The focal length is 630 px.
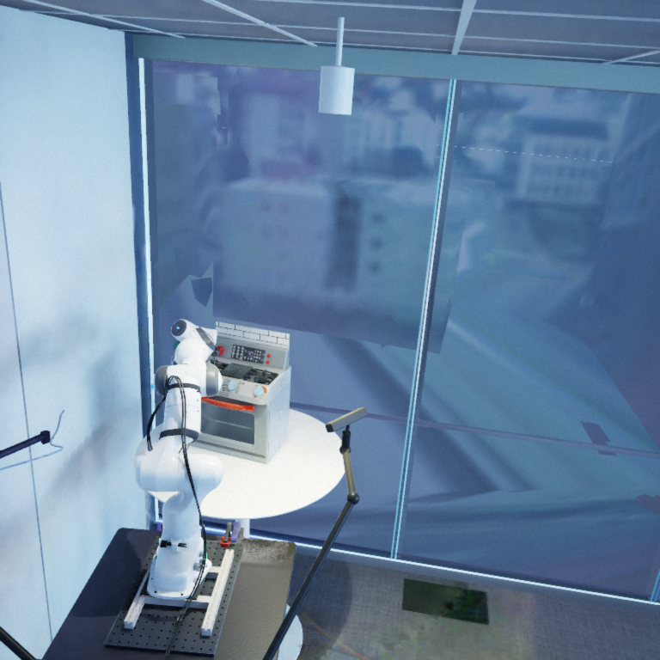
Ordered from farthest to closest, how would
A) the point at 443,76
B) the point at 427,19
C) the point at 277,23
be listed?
1. the point at 443,76
2. the point at 277,23
3. the point at 427,19

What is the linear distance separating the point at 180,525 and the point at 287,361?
0.994 metres

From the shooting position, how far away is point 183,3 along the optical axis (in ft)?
5.351

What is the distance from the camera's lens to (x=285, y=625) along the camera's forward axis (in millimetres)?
1668

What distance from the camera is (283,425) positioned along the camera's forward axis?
9.152 feet

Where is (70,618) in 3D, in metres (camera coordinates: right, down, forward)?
(-0.752, 0.834, 1.831)

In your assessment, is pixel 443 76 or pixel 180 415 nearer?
pixel 180 415

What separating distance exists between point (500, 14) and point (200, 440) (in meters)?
2.016

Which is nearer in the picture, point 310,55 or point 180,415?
point 180,415

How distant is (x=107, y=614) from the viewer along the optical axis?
1850 mm

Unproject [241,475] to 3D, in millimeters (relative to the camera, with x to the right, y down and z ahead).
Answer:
(-361, 597, 2593)

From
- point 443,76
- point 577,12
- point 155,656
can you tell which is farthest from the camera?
point 443,76

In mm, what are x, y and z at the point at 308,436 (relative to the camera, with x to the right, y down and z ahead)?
(-97, 490, 2921)

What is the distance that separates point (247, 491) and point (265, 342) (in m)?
0.637

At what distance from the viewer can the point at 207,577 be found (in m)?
1.986

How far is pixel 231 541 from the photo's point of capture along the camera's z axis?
214.1 centimetres

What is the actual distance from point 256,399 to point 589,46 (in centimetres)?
170.6

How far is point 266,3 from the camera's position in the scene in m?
1.515

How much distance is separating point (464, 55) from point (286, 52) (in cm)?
77.9

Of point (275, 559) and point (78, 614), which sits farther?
point (275, 559)

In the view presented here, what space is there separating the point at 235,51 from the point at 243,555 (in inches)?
84.46

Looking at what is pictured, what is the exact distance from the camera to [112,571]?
2.017 m

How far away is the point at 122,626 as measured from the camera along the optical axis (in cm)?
179.9
